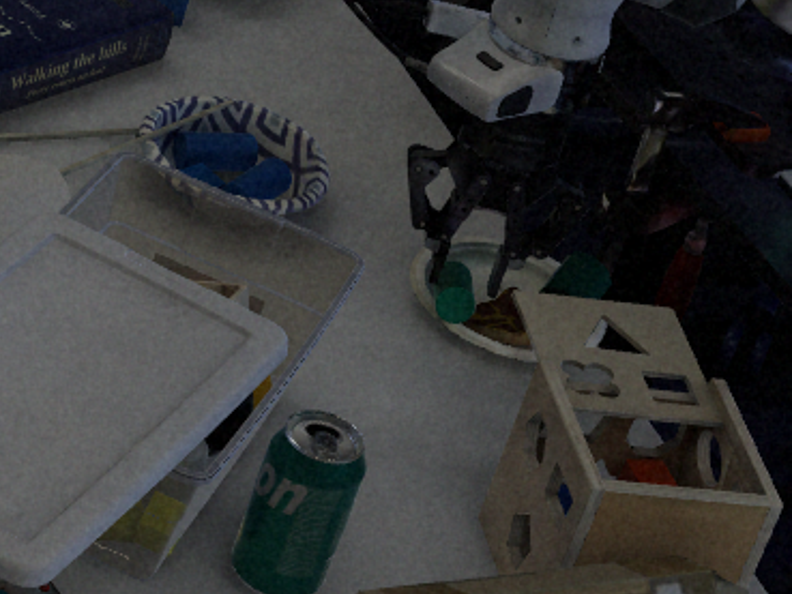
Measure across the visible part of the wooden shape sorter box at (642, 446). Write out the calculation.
Physical span ~ 17.3 cm
Edges: (511, 432), (761, 460)
Apparent span = sqrt((761 - 511)**2 + (460 - 432)**2) = 252 px
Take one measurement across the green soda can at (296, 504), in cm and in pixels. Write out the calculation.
Physical span ~ 6.5 cm
Edges: (253, 489), (347, 523)
Apparent span = sqrt((347 - 253)**2 + (523 - 489)**2) = 100 px
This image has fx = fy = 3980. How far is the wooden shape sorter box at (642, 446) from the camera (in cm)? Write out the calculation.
Depth = focal length * physical span / apparent span = 3980 * 17.3 / 252 = 273.2 cm
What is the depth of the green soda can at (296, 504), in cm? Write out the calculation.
Depth = focal length * physical span / apparent span = 3980 * 6.5 / 100 = 258.7 cm
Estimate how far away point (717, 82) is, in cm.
305.6
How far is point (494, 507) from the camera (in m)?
2.748
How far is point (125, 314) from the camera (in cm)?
263.6
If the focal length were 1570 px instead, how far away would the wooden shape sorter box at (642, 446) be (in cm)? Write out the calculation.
Depth = focal length * physical span / apparent span = 1570 * 17.3 / 252 = 107.8 cm
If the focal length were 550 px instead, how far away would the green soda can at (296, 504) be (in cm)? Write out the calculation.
Depth = focal length * physical span / apparent span = 550 * 6.5 / 100 = 35.8 cm
